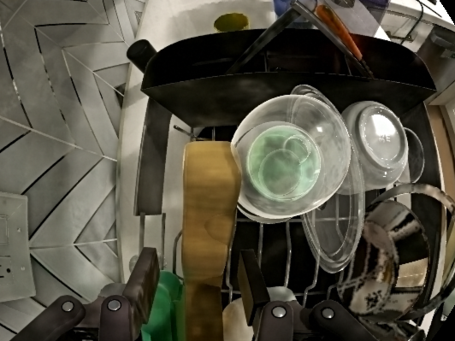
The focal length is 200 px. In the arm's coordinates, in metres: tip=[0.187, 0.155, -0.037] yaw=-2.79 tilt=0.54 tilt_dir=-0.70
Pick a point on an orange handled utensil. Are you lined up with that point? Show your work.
Orange handled utensil: at (328, 16)
Going straight down, the gripper lands at: (215, 247)
Offset right in the picture ≈ 0.105 m
Offset up in the picture ≈ 0.165 m
Picture right, in the arm's axes = (cos(yaw), sin(yaw)) = (cos(-2.79), sin(-2.79)) = (-0.939, -0.344)
Picture up, in the arm's axes = (-sin(yaw), cos(yaw)) = (0.344, -0.939)
Move = offset right × picture right + offset up × picture up = 0.105 × (-0.939, -0.344) + 0.165 × (0.344, -0.939) = (-0.042, -0.191) m
Target = tip + move = (0.187, 0.155) + (-0.042, -0.191) = (0.145, -0.036) m
Distance to move = √((-0.042)² + (-0.191)²) = 0.196 m
Lined up (within 0.02 m)? 0.196 ≥ 0.02, so no
